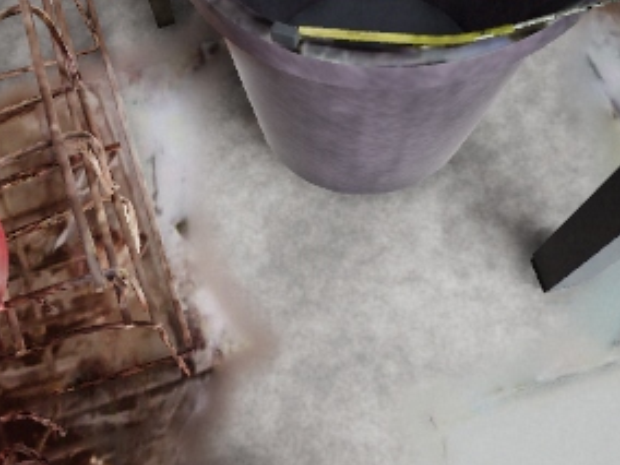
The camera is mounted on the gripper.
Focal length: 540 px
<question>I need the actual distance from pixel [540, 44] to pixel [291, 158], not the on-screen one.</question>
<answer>The distance is about 26.3 cm.</answer>
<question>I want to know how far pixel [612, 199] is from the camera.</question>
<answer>Maybe 45.2 cm.</answer>
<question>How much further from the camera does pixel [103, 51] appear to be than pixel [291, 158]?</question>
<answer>About 10.3 cm.</answer>
